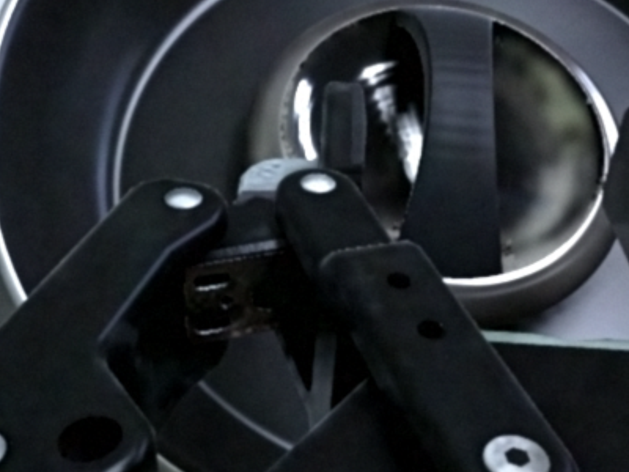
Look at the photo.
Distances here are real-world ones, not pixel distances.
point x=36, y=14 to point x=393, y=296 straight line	14.2cm
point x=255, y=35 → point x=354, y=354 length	15.3cm
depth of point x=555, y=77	21.8cm
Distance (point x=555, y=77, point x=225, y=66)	8.7cm
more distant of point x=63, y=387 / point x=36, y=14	Point x=36, y=14
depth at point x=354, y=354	10.3cm
